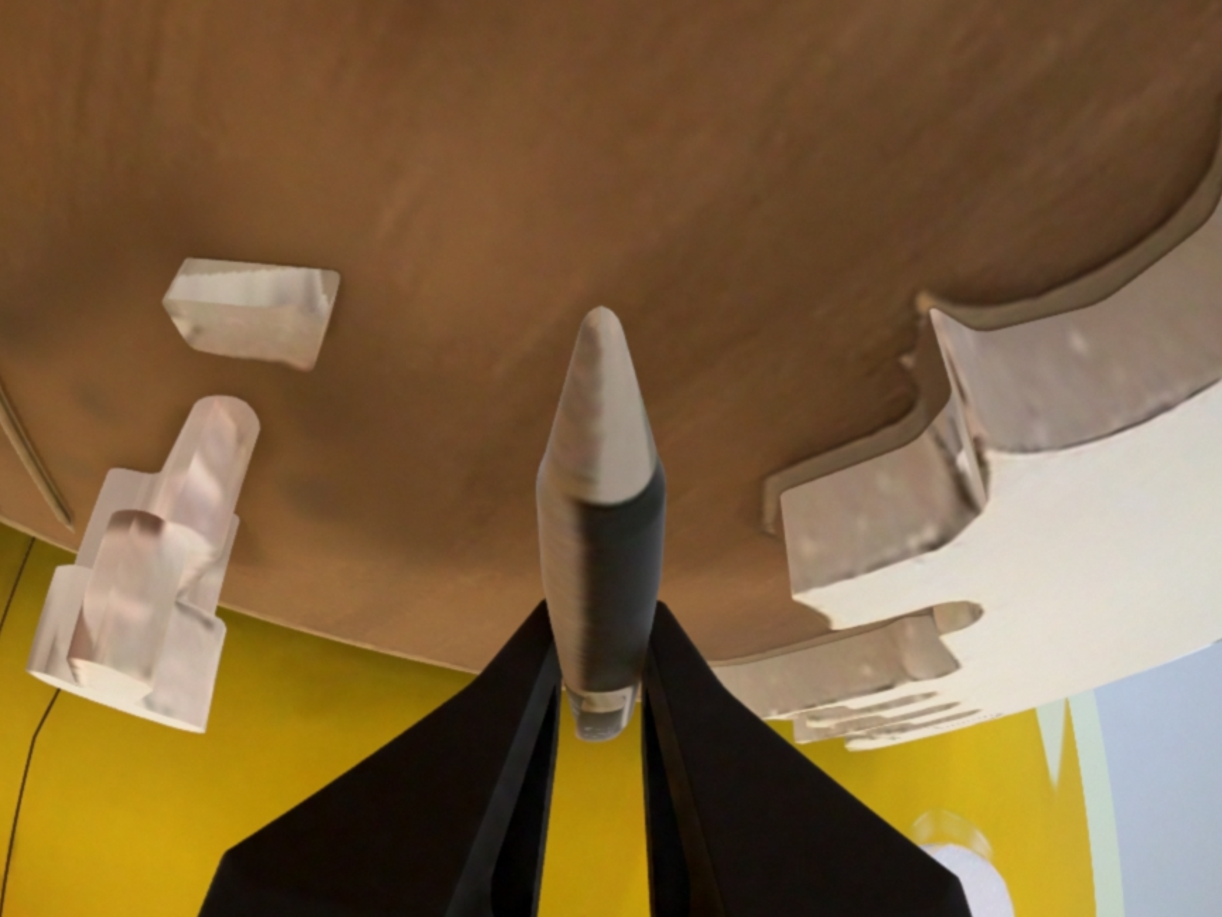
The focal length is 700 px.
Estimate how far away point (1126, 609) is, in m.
0.128
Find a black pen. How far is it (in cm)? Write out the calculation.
Location: (600, 586)
Opposite edges: (538, 523), (664, 523)
Size in pixels = 664 − 538 = 126 px
True size ≈ 1.2 cm
Distance = focal length × true size ÷ size in pixels = 700 × 1.2 ÷ 126 = 6.7 cm
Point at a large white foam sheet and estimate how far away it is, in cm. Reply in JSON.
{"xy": [1191, 446], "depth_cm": 7.1}
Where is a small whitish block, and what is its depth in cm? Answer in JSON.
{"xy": [262, 303], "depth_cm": 7.1}
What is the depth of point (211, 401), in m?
0.095
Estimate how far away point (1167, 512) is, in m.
0.087
